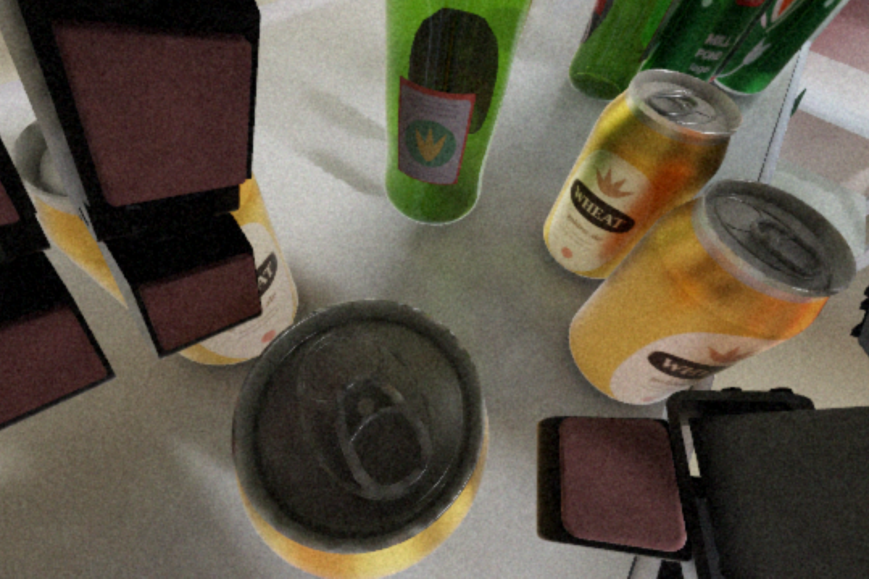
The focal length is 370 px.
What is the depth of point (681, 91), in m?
0.191
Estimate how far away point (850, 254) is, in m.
0.132
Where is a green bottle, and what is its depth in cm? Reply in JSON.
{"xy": [429, 63], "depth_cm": 17.3}
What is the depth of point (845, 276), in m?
0.128
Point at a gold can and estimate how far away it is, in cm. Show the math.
Location: (336, 410)
Endpoints: (232, 438), (488, 438)
Size in pixels = 488 - 232 = 256 px
Physical size ≈ 5.3 cm
Depth = focal length * physical size / size in pixels = 370 * 5.3 / 256 = 7.7 cm
